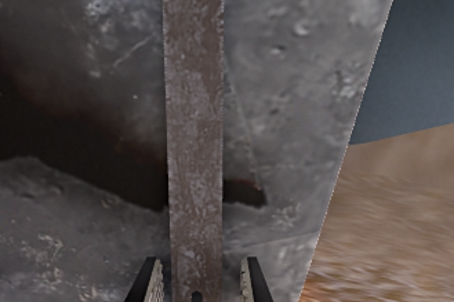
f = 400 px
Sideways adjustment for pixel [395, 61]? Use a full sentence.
The left-right offset of pixel [395, 61] with respect to the end effector is 20 centimeters to the right.
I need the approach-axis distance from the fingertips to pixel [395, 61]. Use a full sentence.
To be level with pixel [395, 61], the gripper must still advance 28 centimeters.
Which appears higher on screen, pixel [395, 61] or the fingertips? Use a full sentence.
Pixel [395, 61] is higher in the picture.
